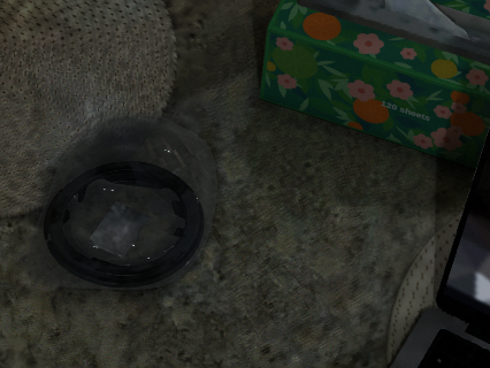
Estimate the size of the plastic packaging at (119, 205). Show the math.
True size ≈ 13.8 cm
Edges: (53, 181), (206, 238)
Size in pixels = √((206 − 53)² + (238 − 181)²) = 163 px
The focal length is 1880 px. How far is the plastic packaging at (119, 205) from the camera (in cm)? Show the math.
Depth = focal length × true size ÷ size in pixels = 1880 × 13.8 ÷ 163 = 159.2 cm
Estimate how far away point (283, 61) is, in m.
1.578
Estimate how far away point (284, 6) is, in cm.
157.2
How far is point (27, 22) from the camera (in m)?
1.660
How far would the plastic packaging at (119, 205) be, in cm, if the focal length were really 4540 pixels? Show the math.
Depth = focal length × true size ÷ size in pixels = 4540 × 13.8 ÷ 163 = 384.4 cm
